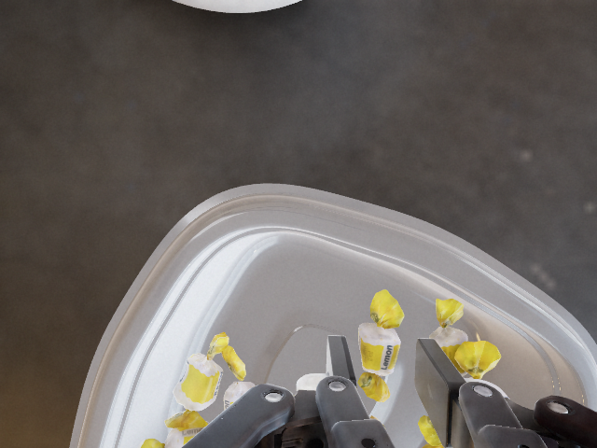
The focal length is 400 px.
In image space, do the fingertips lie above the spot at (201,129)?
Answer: No
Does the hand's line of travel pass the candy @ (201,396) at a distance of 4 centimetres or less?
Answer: No
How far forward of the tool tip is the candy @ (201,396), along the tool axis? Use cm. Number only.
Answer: 1
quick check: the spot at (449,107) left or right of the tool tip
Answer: right
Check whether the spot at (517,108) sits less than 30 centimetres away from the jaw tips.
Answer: Yes
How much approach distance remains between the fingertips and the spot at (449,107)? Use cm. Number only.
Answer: 3
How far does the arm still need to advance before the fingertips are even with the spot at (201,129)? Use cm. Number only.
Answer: 3
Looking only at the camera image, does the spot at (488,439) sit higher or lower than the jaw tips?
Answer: Lower
